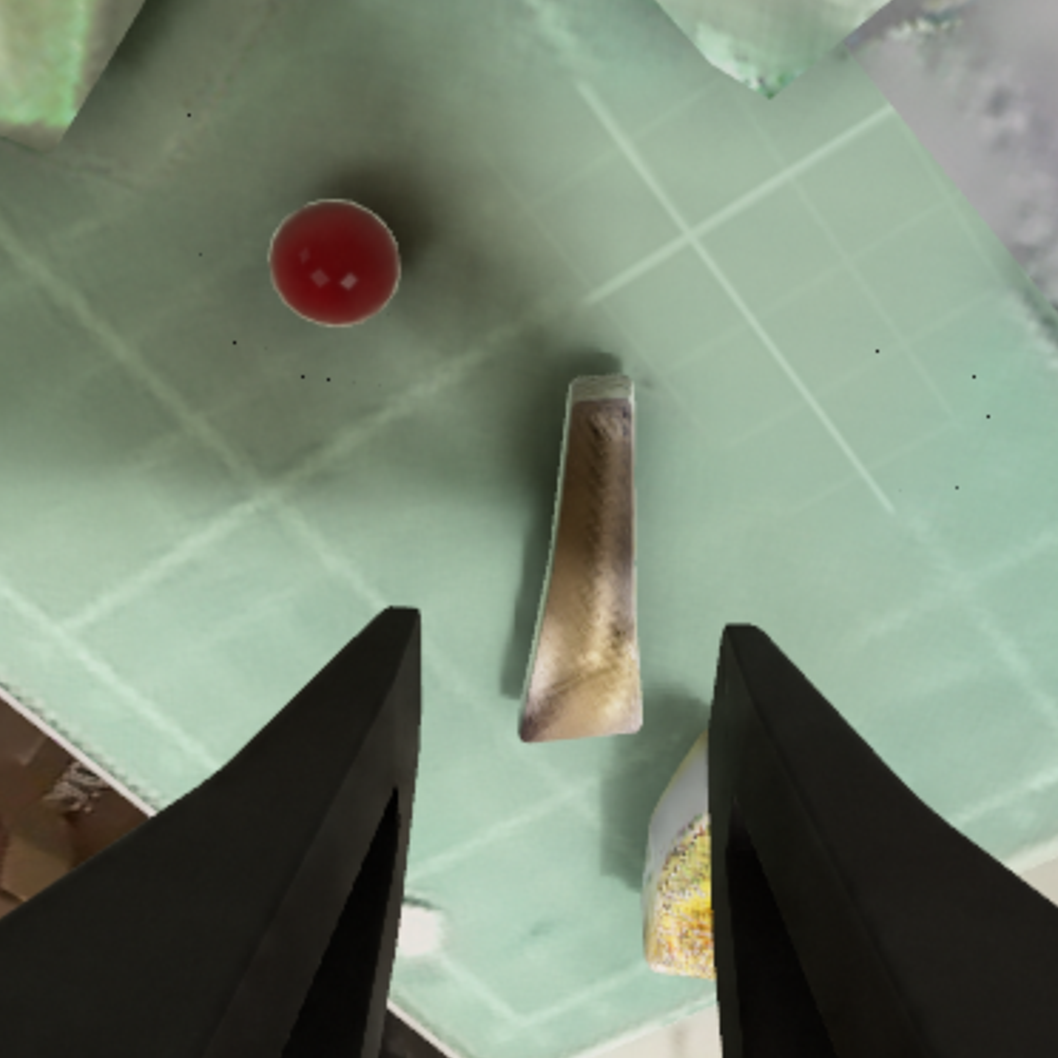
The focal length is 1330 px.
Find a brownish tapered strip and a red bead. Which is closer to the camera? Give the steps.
Brownish tapered strip: at (575, 698), depth: about 13.6 cm
Red bead: at (319, 240), depth: about 10.6 cm
Comparison: 10.6 < 13.6
Answer: red bead
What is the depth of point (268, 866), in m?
0.066
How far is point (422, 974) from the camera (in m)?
0.167
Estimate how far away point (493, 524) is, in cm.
13.2
